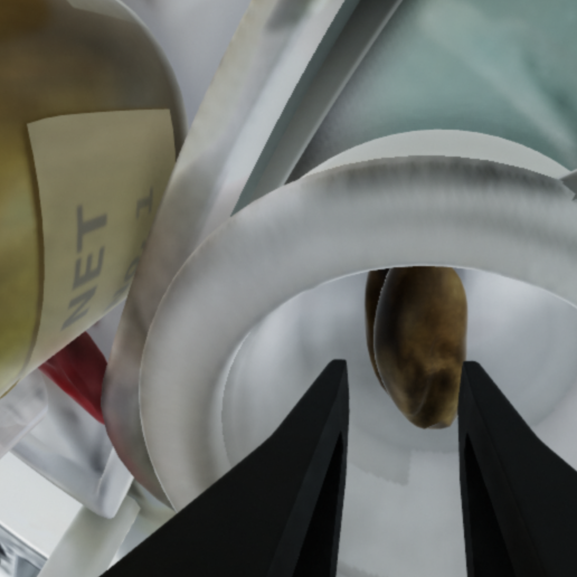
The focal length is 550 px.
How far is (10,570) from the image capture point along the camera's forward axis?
351 mm

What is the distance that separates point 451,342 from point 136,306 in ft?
0.256

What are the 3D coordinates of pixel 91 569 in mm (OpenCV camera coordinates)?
(-91, 119, 207)

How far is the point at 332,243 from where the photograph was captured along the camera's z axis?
76mm

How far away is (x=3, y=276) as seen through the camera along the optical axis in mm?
87

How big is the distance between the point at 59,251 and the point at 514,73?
108 mm

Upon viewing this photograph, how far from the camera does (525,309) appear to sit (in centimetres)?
13.0

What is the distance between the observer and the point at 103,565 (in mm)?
214

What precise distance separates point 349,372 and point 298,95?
0.253 ft

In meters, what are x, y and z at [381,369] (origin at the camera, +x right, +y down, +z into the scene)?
(0.021, 0.018, 0.120)

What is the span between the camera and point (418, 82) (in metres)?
0.123

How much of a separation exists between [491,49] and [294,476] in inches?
4.11

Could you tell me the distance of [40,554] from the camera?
313 mm

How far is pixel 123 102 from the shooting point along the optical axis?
0.113 m

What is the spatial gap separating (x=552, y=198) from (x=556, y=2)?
0.242ft

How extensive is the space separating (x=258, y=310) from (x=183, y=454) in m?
0.038

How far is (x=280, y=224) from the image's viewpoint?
0.252 feet

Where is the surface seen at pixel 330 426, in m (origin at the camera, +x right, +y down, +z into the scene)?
(0.007, 0.023, 0.088)
